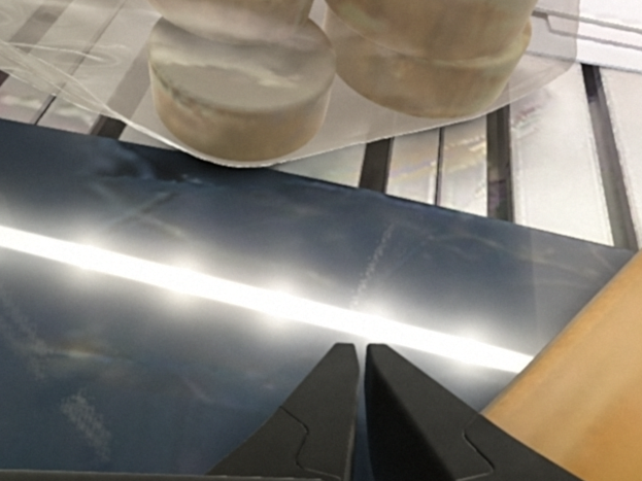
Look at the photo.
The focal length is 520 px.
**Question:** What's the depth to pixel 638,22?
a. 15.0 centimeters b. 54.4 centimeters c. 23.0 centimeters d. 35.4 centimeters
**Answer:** c.

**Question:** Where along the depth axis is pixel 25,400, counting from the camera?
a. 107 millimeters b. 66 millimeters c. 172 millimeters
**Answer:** a.

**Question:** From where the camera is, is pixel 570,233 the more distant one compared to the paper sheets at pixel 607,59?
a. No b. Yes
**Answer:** a.

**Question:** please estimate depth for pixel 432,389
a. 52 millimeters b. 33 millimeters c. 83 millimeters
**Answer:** c.

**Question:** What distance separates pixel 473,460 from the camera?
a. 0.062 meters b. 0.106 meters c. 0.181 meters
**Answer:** a.

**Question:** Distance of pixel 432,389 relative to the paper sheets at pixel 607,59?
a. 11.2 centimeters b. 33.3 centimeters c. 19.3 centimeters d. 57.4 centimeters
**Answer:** c.

